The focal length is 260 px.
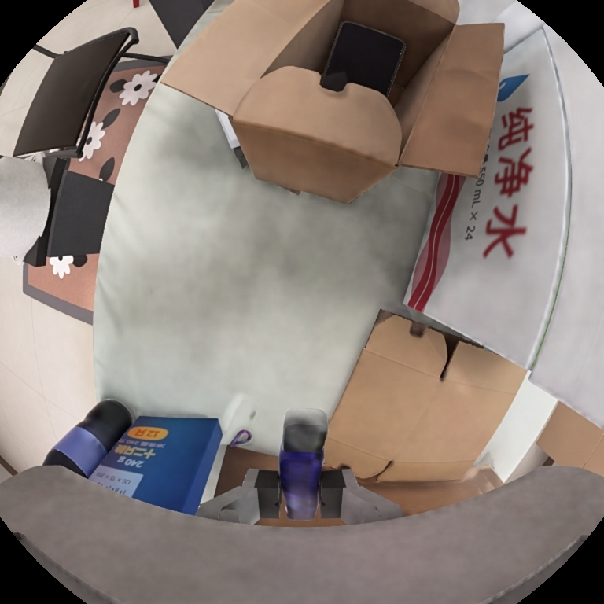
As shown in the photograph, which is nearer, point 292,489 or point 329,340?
point 292,489

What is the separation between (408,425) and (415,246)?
0.757ft

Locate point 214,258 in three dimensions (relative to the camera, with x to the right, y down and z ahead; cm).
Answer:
(-10.0, -5.0, 27.7)

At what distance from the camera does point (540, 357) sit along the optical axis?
0.10 meters

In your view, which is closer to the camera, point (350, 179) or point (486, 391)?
point (350, 179)

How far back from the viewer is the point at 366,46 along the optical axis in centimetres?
16.3

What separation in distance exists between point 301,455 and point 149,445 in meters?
0.28

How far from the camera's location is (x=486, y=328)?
0.15m

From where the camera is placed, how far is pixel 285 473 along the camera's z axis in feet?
0.28

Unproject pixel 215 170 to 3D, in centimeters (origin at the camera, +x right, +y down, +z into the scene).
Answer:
(-9.9, -15.2, 25.7)

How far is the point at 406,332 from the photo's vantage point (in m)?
0.29

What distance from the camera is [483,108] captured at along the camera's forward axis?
0.09m

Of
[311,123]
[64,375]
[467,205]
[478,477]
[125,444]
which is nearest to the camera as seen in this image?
[311,123]

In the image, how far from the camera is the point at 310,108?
122 mm

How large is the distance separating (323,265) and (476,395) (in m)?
0.28

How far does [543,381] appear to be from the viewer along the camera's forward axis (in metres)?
0.10

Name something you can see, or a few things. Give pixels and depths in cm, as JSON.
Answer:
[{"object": "black chair", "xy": [74, 125], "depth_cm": 37.3}]

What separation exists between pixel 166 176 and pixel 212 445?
33.9cm
